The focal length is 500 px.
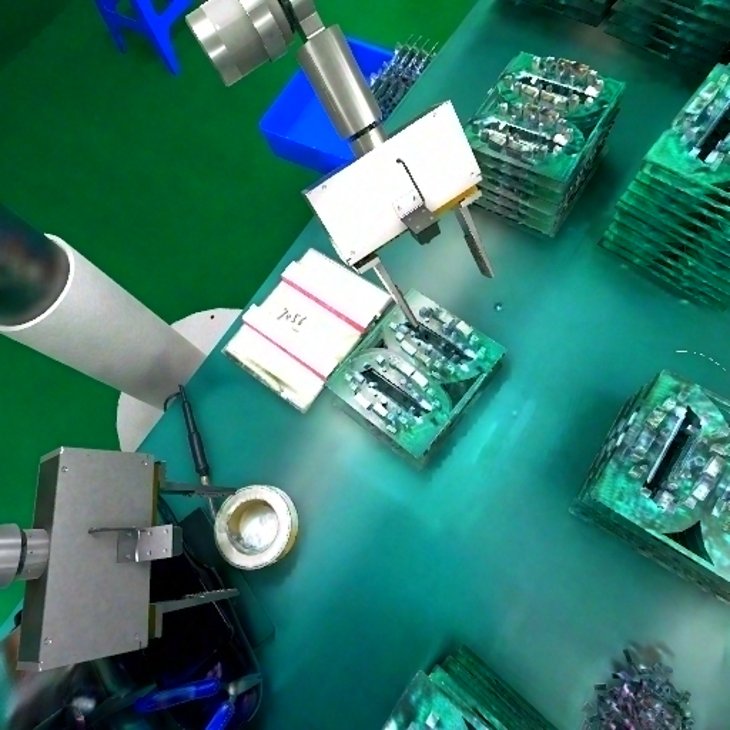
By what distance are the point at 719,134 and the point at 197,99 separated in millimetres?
1991

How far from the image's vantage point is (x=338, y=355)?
27.37 inches

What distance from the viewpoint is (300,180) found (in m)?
1.818

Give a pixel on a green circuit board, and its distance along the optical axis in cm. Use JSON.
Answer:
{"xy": [419, 381], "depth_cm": 61.0}

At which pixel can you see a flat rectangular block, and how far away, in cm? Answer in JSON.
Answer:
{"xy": [298, 351], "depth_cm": 69.2}

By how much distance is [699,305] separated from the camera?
25.35 inches

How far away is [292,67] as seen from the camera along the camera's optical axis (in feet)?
6.638

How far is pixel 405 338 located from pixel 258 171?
146.2 centimetres

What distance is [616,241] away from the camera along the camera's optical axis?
2.186 feet

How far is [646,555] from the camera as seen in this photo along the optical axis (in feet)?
1.815

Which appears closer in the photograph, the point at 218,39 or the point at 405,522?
the point at 218,39

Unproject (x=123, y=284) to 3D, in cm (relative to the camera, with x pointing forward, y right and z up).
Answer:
(178.2, -85.9, 28.6)

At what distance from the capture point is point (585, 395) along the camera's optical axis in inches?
24.71

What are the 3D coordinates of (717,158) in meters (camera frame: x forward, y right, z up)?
(0.496, 0.349, 0.204)

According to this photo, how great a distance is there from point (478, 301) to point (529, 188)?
0.159 metres

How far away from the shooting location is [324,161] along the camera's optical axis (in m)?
1.031

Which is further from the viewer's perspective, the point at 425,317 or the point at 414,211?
the point at 425,317

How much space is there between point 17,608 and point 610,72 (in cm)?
115.4

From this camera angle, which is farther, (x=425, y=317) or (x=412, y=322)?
(x=425, y=317)
